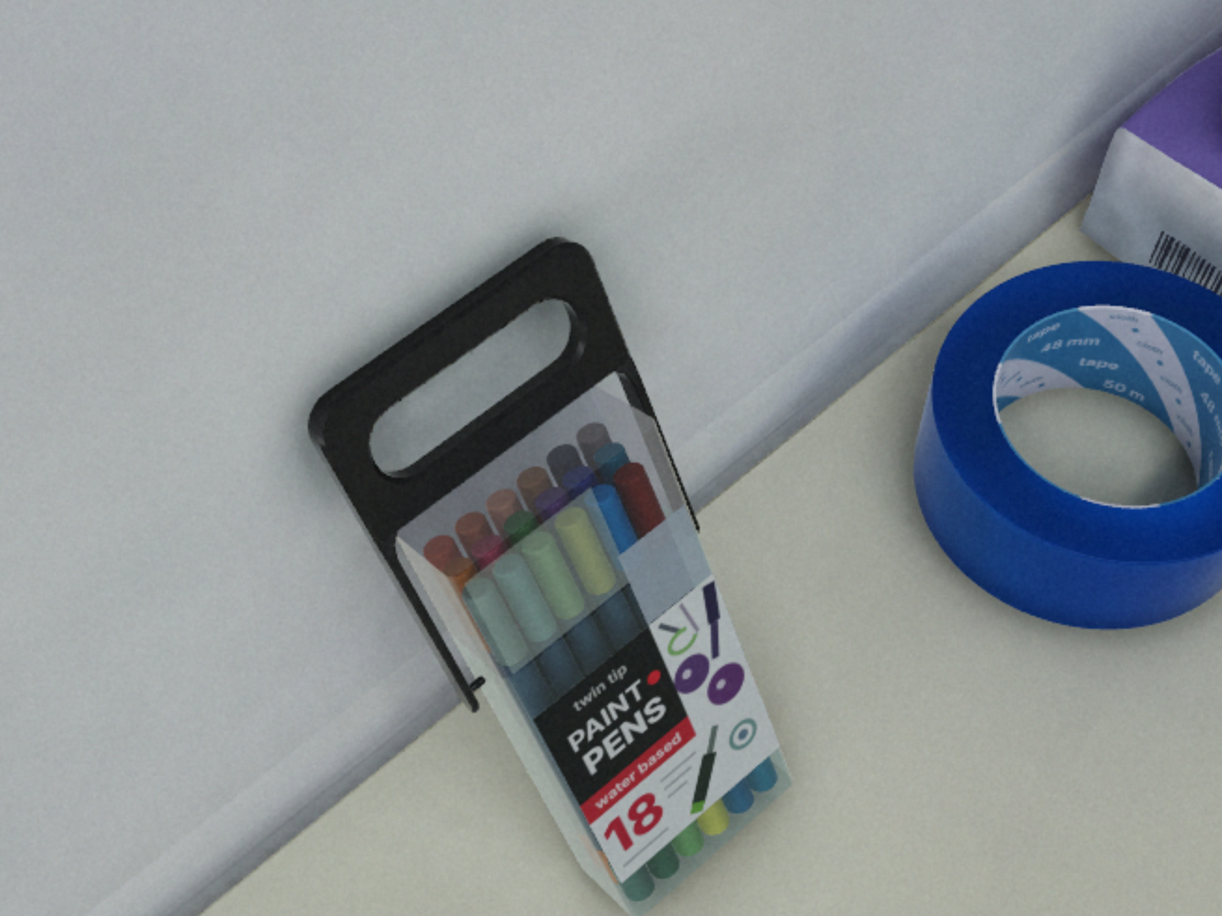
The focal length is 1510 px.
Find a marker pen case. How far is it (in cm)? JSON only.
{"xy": [637, 810], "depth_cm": 43.1}
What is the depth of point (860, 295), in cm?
52.6
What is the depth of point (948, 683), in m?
0.50
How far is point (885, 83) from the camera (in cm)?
43.5
